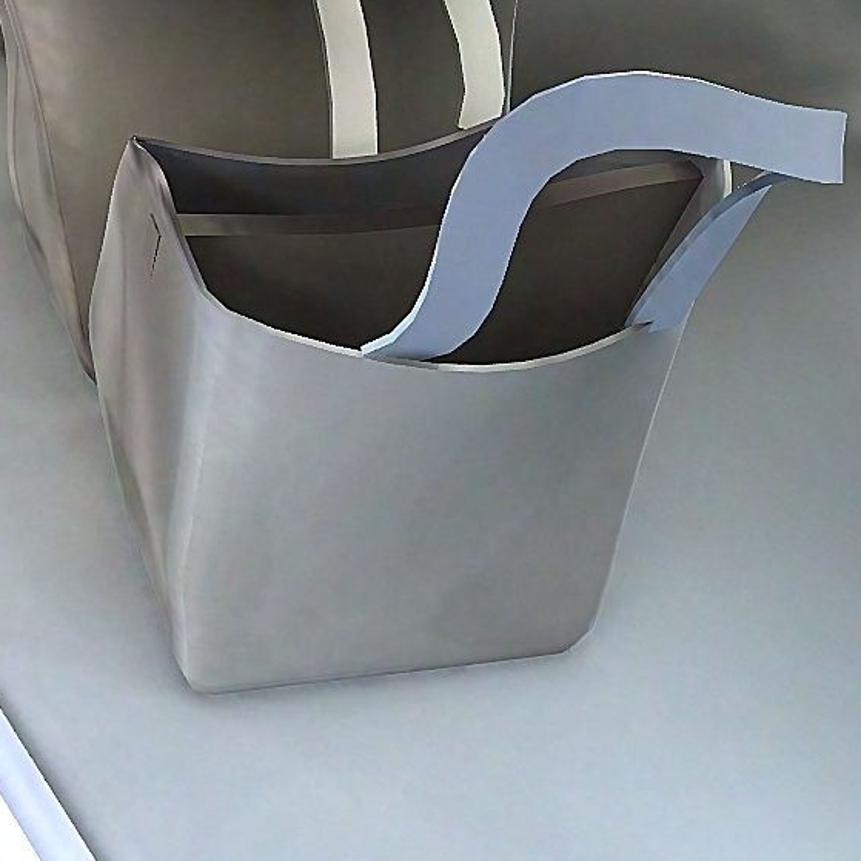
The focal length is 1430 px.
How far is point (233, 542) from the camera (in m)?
0.546
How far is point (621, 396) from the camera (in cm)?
53.2
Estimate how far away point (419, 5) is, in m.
0.608
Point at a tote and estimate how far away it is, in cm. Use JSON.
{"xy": [347, 361], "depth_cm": 45.2}
